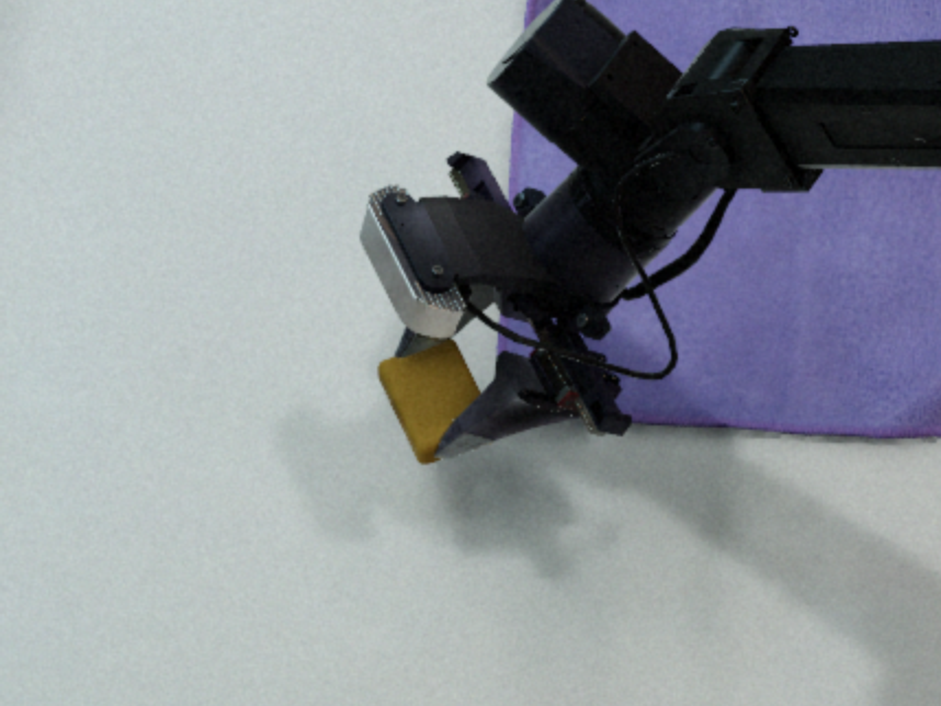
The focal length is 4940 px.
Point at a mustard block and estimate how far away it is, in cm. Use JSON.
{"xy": [435, 384], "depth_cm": 239.4}
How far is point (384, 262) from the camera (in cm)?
229.5
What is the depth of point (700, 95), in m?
2.23
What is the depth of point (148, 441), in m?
2.44
